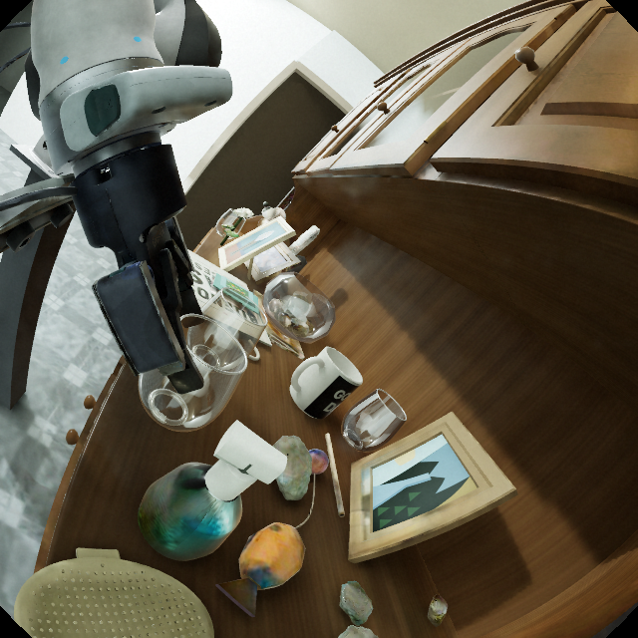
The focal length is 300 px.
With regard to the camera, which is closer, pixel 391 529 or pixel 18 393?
pixel 391 529

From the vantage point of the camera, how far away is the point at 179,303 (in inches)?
6.82

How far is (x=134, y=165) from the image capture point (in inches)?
4.92

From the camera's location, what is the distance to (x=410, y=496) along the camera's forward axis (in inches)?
11.04

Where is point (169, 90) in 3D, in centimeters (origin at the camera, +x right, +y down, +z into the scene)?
(-6.2, -9.5, 8.6)

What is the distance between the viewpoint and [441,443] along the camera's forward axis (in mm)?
334

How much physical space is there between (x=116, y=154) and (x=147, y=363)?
12.0 cm

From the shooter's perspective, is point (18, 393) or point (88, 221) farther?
point (18, 393)

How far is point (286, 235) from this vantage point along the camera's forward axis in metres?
0.677

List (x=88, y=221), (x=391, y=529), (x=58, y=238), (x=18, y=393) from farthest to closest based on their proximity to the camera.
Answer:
(x=18, y=393)
(x=58, y=238)
(x=391, y=529)
(x=88, y=221)

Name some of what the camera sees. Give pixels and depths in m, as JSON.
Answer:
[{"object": "glass door", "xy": [446, 93], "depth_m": 0.360}, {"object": "toy fish", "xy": [270, 553], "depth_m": 0.162}, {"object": "spray bottle", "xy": [188, 506], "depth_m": 0.129}]

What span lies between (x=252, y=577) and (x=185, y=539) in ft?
0.190

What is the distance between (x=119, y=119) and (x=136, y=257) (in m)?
0.085

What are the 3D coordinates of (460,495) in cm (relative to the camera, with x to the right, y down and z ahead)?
(14.4, 18.0, 24.0)

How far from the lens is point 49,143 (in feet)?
0.313

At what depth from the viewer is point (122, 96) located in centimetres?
7.5

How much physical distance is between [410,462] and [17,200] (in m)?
0.443

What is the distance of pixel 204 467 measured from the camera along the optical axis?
0.498ft
